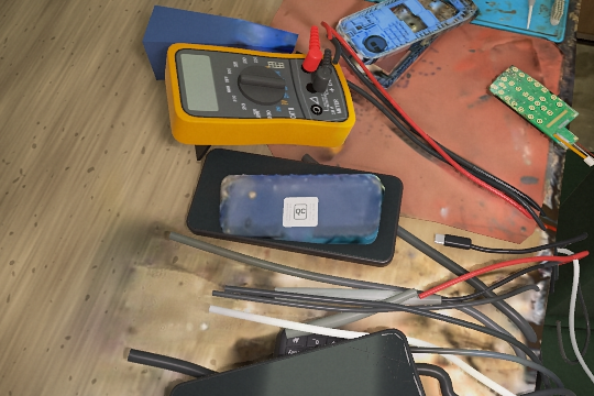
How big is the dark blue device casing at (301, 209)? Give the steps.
True span ≈ 12.5 cm
Edges: (220, 209), (381, 209)
Span in the image = 381 - 220 = 161 px
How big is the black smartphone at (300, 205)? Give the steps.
True span ≈ 16.4 cm
Edges: (195, 187), (398, 223)
Span in the image = √((398 - 195)² + (223 - 187)²) = 206 px
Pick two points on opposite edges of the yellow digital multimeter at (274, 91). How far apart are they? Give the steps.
True span ≈ 14.9 cm
Edges: (168, 105), (347, 83)
Span in the image = √((347 - 168)² + (105 - 83)²) = 180 px
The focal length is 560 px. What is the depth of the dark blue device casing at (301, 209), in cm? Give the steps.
Depth = focal length × true span / span in the image = 560 × 12.5 / 161 = 43.5 cm
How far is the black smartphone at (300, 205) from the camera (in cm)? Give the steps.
Depth = focal length × true span / span in the image = 560 × 16.4 / 206 = 44.6 cm
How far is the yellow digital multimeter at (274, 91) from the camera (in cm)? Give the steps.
Depth = focal length × true span / span in the image = 560 × 14.9 / 180 = 46.4 cm
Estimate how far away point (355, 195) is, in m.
0.437
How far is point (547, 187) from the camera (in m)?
0.460
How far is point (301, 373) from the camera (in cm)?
37.5
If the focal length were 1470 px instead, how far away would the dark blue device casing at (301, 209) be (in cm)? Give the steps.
Depth = focal length × true span / span in the image = 1470 × 12.5 / 161 = 114.1 cm
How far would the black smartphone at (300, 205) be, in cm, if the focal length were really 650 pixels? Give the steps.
Depth = focal length × true span / span in the image = 650 × 16.4 / 206 = 51.7 cm
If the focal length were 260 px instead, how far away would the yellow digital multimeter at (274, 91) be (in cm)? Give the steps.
Depth = focal length × true span / span in the image = 260 × 14.9 / 180 = 21.5 cm
